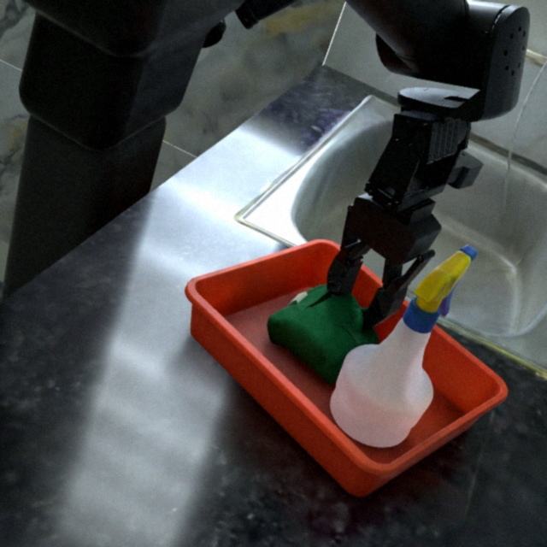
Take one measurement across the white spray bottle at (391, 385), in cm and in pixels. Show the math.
Real size ≈ 9.5 cm
Edge pixels: (343, 360), (429, 405)
Size in pixels = √((429 - 343)² + (405 - 360)²) = 97 px
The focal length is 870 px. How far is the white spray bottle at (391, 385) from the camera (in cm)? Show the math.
Distance from the camera = focal length × real size / size in pixels = 870 × 9.5 / 97 = 85.2 cm
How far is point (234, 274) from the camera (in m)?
0.956
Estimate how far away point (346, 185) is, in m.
1.576
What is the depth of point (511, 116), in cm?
160.6
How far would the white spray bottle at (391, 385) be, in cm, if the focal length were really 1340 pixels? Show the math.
Distance from the camera = focal length × real size / size in pixels = 1340 × 9.5 / 97 = 131.2 cm
